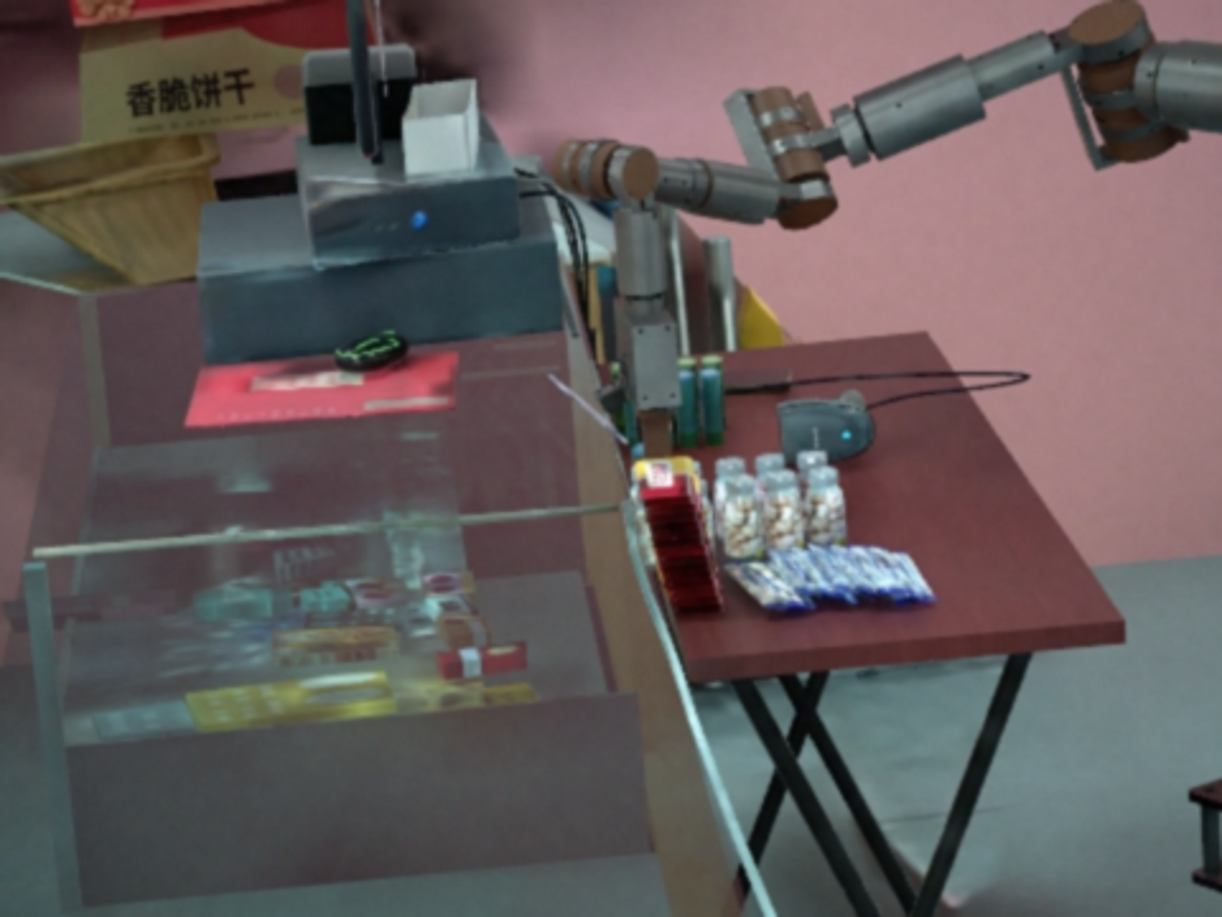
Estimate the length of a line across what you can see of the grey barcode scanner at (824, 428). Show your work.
Real span ≈ 9.9 cm
Endpoints: (779, 437), (872, 420)
Span in pixels = √((872 − 779)² + (437 − 420)²) = 95 px
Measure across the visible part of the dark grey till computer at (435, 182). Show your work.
Real span ≈ 24.0 cm
Endpoints: (300, 203), (514, 171)
Span in pixels = √((514 − 300)² + (203 − 171)²) = 216 px
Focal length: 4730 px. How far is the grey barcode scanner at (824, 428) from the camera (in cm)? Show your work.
Depth = focal length × real span ÷ span in pixels = 4730 × 9.9 ÷ 95 = 492.9 cm
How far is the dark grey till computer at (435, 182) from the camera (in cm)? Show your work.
Depth = focal length × real span ÷ span in pixels = 4730 × 24.0 ÷ 216 = 525.6 cm
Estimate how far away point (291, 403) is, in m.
4.96
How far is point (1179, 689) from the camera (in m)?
6.57
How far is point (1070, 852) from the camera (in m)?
5.95
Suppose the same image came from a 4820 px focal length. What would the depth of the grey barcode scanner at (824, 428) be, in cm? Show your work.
Depth = focal length × real span ÷ span in pixels = 4820 × 9.9 ÷ 95 = 502.3 cm
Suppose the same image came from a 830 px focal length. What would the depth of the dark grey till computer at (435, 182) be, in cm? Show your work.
Depth = focal length × real span ÷ span in pixels = 830 × 24.0 ÷ 216 = 92.2 cm
